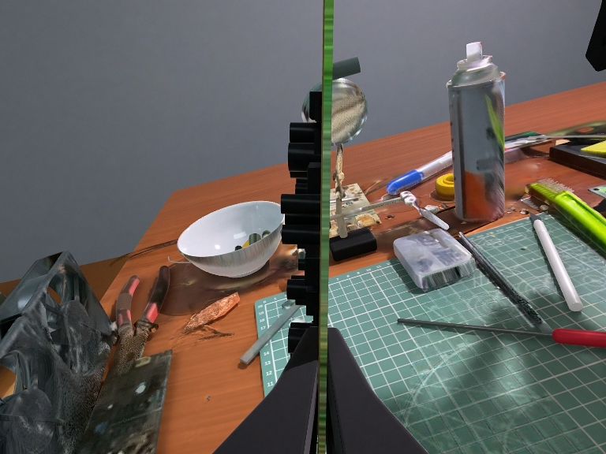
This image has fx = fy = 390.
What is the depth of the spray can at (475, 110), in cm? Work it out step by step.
Physical span ≈ 16.2 cm
Endpoints: (475, 222), (476, 41)
Span in the image = √((476 - 475)² + (222 - 41)²) = 181 px
Depth = focal length · physical span / span in the image = 390 · 16.2 / 181 = 34.9 cm
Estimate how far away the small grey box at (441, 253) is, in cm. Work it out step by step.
Physical span ≈ 5.2 cm
Endpoints: (403, 267), (463, 246)
Span in the image = √((463 - 403)² + (267 - 246)²) = 64 px
Depth = focal length · physical span / span in the image = 390 · 5.2 / 64 = 31.7 cm
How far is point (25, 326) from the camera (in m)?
0.240
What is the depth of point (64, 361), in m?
0.280
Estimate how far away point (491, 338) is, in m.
0.254
